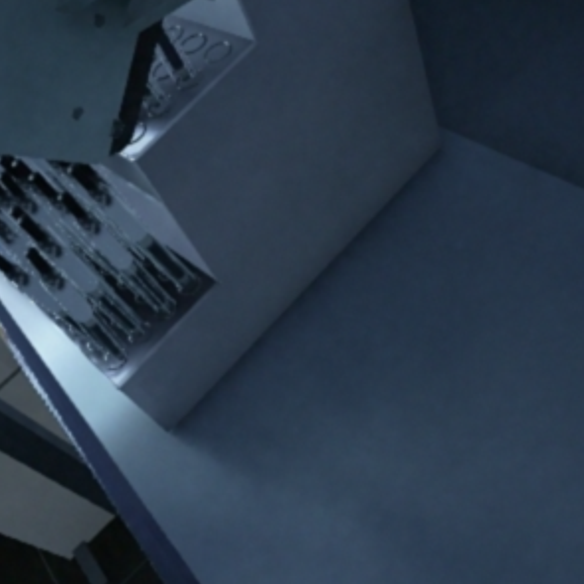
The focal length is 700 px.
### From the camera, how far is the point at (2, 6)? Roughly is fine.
5 inches.

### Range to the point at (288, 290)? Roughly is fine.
16 inches.

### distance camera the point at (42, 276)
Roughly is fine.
12 inches.

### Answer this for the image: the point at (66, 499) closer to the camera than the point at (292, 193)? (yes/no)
No.

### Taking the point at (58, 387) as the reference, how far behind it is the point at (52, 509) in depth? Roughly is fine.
47 inches.

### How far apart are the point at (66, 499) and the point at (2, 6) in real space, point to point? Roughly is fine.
67 inches.

